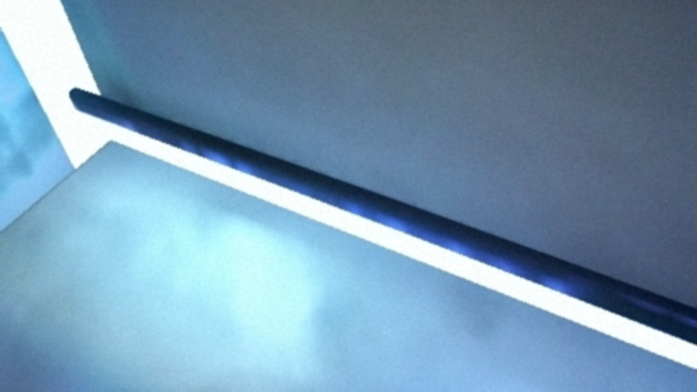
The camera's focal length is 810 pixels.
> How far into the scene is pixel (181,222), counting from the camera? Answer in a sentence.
Seen from the camera, pixel (181,222) lies at a depth of 0.467 metres.
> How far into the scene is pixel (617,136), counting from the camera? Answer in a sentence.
Seen from the camera, pixel (617,136) lies at a depth of 0.284 metres.
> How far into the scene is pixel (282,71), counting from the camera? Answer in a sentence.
Seen from the camera, pixel (282,71) lies at a depth of 0.377 metres.
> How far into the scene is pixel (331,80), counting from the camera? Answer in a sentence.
Seen from the camera, pixel (331,80) lies at a depth of 0.360 metres.
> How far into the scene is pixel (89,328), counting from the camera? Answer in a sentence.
Seen from the camera, pixel (89,328) lies at a depth of 0.420 metres.
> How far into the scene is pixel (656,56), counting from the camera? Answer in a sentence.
Seen from the camera, pixel (656,56) lies at a depth of 0.255 metres.
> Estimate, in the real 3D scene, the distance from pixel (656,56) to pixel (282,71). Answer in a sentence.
The distance of pixel (656,56) from pixel (282,71) is about 0.178 metres.
